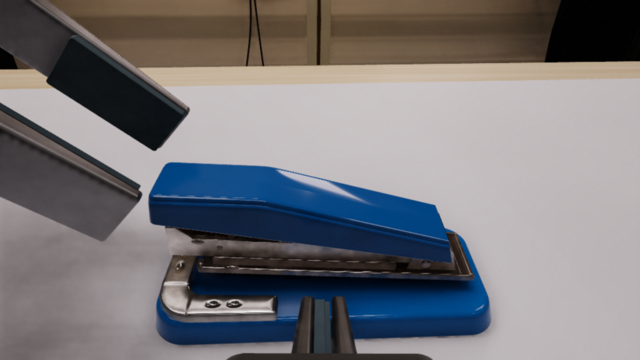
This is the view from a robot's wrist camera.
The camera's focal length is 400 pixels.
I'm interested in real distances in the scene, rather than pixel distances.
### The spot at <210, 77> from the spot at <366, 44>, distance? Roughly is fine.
The Euclidean distance from the spot at <210, 77> to the spot at <366, 44> measures 114 centimetres.

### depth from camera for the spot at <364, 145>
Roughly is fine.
Relative to the camera, the spot at <364, 145> sits at a depth of 27 centimetres.

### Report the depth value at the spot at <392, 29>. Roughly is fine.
The scene depth at the spot at <392, 29> is 142 centimetres.

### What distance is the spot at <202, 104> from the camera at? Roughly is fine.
The scene depth at the spot at <202, 104> is 31 centimetres.

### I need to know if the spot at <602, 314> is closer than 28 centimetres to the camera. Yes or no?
yes

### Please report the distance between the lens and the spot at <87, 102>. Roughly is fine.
The camera sees the spot at <87, 102> at a depth of 14 centimetres.

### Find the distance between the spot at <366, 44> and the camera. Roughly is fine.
The distance from the camera to the spot at <366, 44> is 145 centimetres.

